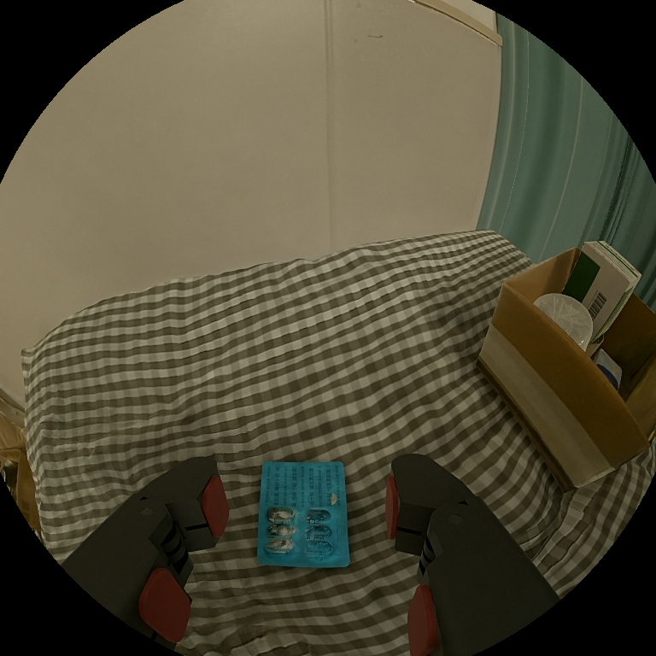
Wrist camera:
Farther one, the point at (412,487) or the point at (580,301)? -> point at (580,301)
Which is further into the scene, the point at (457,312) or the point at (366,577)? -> point at (457,312)
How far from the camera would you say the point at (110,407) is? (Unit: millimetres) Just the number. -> 180
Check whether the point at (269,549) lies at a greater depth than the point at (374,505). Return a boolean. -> false
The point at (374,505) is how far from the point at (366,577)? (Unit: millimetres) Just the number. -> 65
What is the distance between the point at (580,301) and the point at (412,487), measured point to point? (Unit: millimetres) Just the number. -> 261
